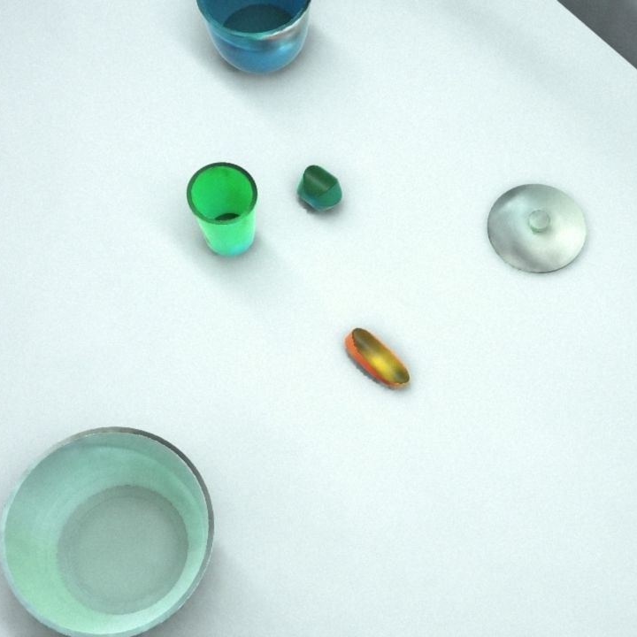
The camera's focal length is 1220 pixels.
Please work out how wide the grey-green lid located at column 548, row 224 is. Use cm.
9.1 cm
Looking at the picture, what's the actual width of the green cup located at column 231, row 202? Use cm.
5.7 cm
Based on this photo, what's the distance between the green bowl located at column 106, row 500 and the orange curved toy located at column 387, row 364? Use cm.
26.1 cm
